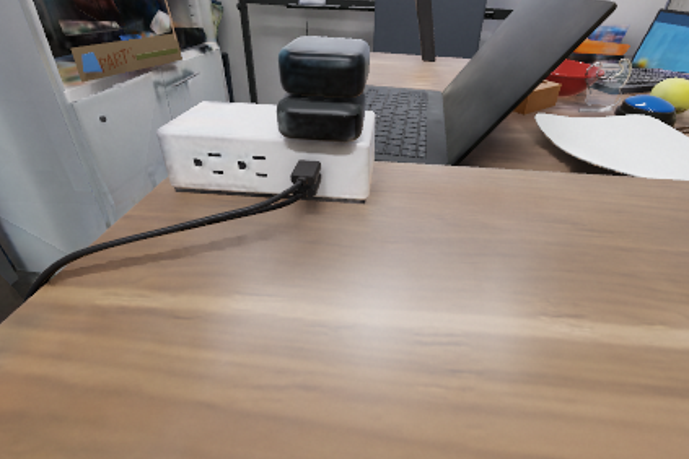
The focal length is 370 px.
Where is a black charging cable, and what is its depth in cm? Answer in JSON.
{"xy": [202, 222], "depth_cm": 19.5}
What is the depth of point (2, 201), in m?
1.22
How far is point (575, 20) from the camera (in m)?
0.37
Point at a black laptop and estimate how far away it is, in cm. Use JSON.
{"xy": [481, 98], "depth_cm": 47.3}
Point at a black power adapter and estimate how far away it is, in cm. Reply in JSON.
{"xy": [339, 75], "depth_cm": 21.8}
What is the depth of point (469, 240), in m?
0.24
